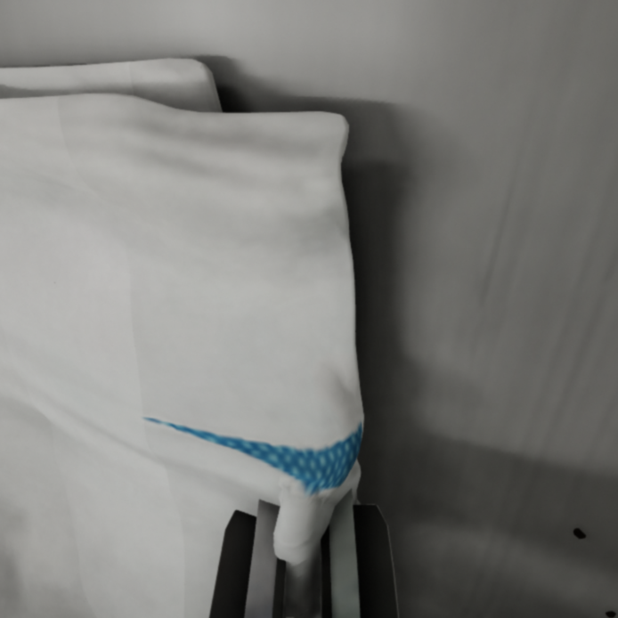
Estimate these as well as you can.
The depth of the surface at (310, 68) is 9.6 centimeters.
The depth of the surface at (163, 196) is 8.3 centimeters.
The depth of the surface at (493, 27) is 8.4 centimeters.
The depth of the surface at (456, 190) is 9.9 centimeters.
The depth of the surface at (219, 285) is 9.8 centimeters.
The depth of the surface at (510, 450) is 12.3 centimeters.
